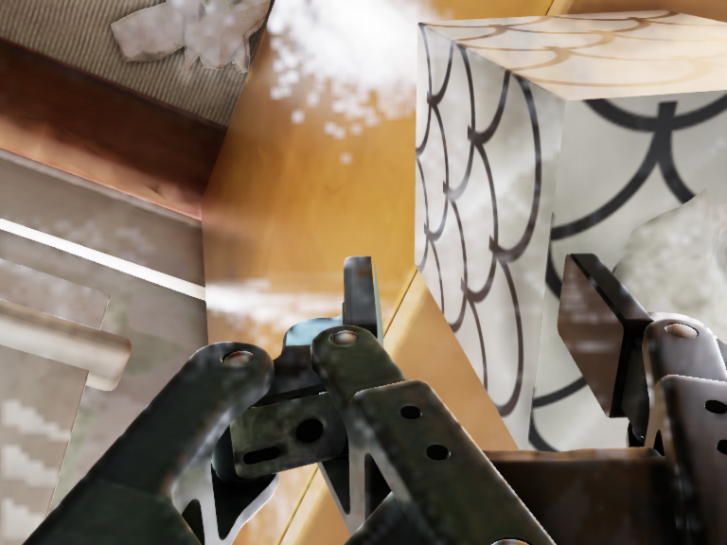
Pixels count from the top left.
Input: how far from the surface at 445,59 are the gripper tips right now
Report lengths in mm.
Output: 108 mm
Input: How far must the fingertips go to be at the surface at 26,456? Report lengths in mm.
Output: 428 mm
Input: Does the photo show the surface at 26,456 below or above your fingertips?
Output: below
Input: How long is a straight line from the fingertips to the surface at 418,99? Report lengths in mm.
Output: 138 mm
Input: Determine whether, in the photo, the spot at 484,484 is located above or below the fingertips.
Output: below
